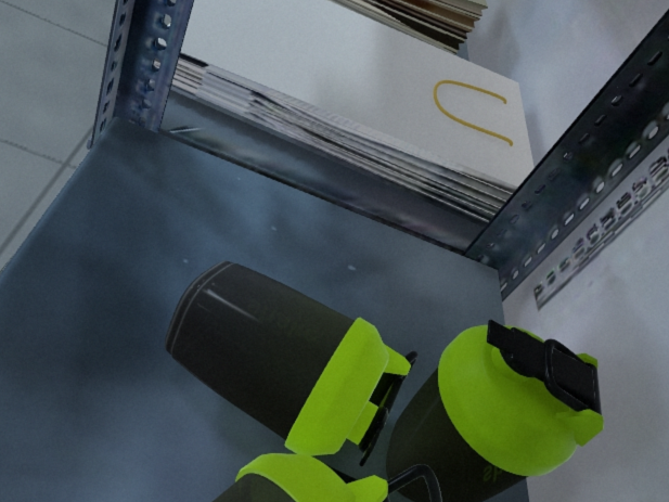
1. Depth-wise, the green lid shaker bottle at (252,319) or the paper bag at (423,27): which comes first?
the green lid shaker bottle
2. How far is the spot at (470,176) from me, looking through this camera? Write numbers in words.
fifty-seven centimetres
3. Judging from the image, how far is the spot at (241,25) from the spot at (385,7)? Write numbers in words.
thirty-one centimetres
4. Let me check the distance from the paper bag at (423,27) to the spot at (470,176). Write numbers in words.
thirty-seven centimetres
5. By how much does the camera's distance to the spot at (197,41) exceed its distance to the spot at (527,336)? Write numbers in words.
twenty-three centimetres
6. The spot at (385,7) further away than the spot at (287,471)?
yes
